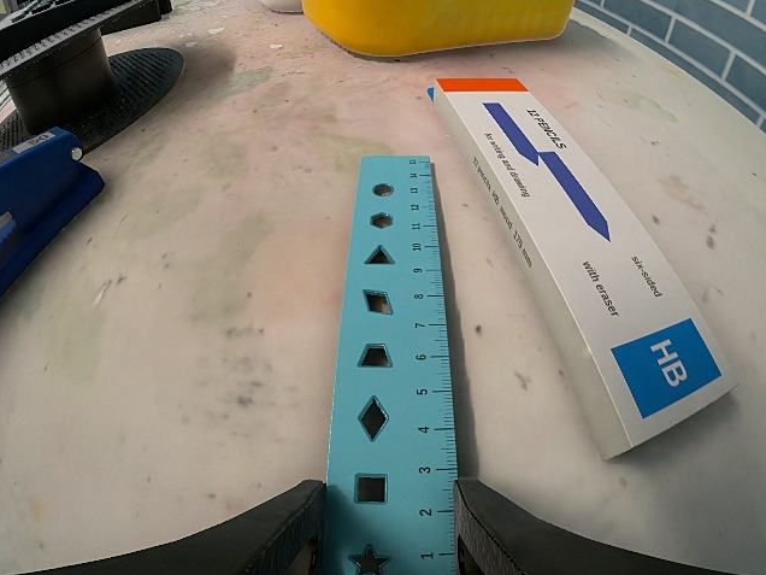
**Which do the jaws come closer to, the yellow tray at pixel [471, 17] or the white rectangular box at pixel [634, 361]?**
The white rectangular box.

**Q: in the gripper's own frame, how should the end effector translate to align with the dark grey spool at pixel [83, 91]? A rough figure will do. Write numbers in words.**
Twenty-one centimetres left, then sixteen centimetres up.

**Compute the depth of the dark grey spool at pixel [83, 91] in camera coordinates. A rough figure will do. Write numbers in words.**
Nineteen centimetres.

